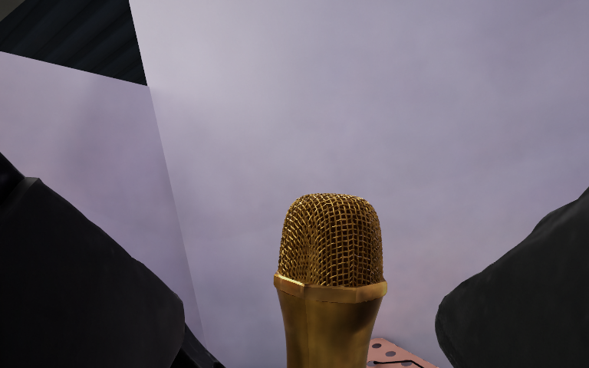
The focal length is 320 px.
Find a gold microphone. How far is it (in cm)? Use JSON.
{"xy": [348, 300], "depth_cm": 12.0}
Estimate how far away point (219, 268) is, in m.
0.864
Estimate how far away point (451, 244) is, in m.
0.590
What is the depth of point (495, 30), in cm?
53.8
